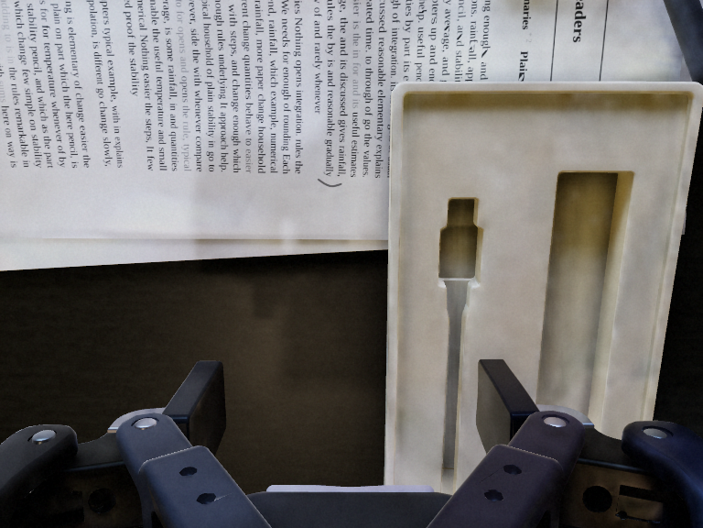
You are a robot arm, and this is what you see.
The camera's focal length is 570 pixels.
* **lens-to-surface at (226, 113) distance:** 7.6 in
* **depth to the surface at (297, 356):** 8.5 in
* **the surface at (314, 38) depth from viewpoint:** 7.3 in
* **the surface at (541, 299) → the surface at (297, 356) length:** 3.6 in
